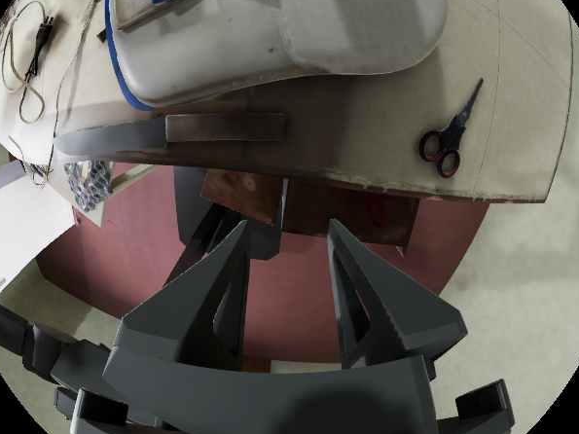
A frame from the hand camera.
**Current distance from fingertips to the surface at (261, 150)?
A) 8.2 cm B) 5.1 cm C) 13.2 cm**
C

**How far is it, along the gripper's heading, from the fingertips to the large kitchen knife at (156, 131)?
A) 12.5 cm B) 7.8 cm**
A

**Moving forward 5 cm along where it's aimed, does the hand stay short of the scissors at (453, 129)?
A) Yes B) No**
A

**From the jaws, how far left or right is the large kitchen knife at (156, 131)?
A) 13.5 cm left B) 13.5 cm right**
A

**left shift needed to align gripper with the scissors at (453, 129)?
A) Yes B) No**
B

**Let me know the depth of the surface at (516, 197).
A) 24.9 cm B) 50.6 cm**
A

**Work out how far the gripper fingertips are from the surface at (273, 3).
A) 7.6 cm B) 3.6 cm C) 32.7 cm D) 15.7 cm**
D

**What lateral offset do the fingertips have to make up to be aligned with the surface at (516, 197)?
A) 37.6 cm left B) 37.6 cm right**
B

